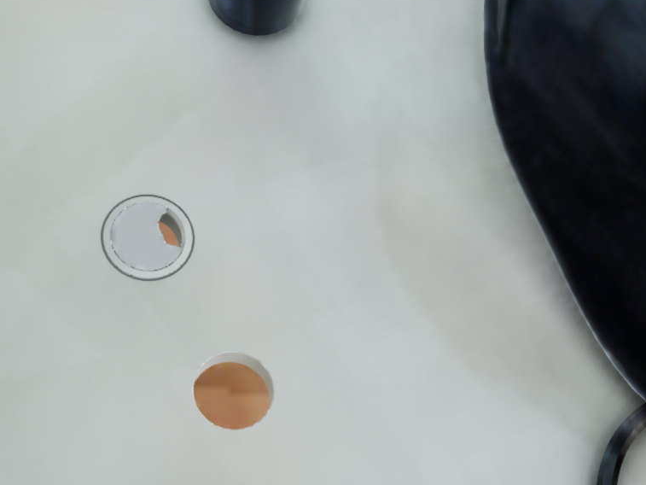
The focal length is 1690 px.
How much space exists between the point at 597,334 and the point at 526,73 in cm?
18.7

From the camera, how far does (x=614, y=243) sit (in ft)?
3.693

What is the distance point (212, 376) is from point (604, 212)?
852 millimetres

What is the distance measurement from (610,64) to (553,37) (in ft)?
0.138

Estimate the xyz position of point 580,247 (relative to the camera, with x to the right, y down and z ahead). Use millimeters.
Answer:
(174, 3, 1140)

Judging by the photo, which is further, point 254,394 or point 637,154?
point 254,394

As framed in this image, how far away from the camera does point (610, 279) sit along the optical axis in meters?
1.136

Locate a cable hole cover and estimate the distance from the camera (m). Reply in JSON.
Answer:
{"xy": [127, 235], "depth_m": 1.166}

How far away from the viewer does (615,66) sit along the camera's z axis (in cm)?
111.8

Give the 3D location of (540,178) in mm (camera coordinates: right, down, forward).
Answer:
(146, -43, 1133)

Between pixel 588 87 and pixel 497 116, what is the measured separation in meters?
0.065

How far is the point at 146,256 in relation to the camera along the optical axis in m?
1.162

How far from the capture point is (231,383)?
1.898 metres

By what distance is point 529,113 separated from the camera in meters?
1.124

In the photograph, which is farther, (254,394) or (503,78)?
(254,394)

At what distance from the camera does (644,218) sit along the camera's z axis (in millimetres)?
1115

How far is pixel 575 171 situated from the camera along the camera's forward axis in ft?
3.658
